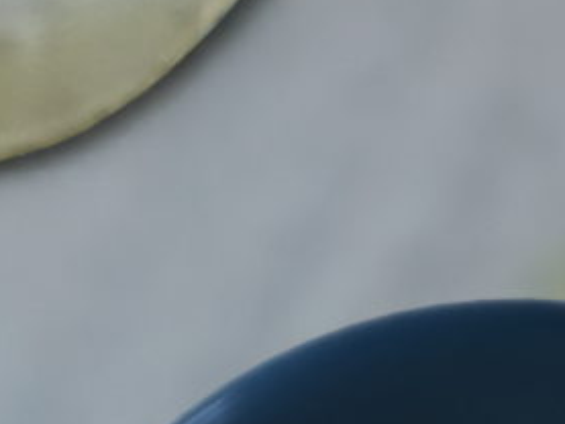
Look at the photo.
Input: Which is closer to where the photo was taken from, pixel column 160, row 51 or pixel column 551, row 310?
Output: pixel column 551, row 310
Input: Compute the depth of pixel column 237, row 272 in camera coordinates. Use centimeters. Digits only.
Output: 39.9
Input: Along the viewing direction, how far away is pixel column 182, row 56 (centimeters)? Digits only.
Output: 41.4
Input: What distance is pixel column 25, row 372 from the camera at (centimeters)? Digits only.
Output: 39.3
